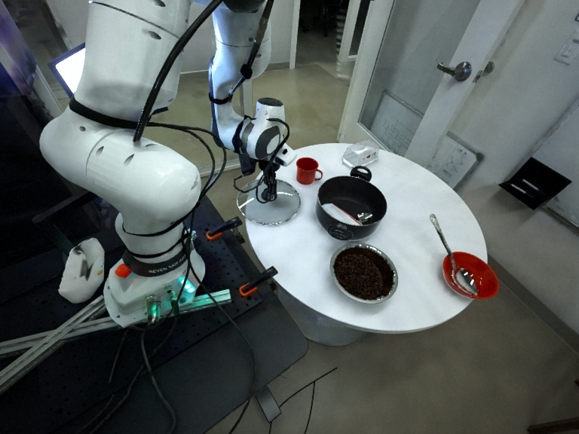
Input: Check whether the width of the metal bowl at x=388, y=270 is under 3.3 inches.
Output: No.
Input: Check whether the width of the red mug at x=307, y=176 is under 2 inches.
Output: No.
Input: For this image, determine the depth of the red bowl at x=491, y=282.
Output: 33.1 inches.
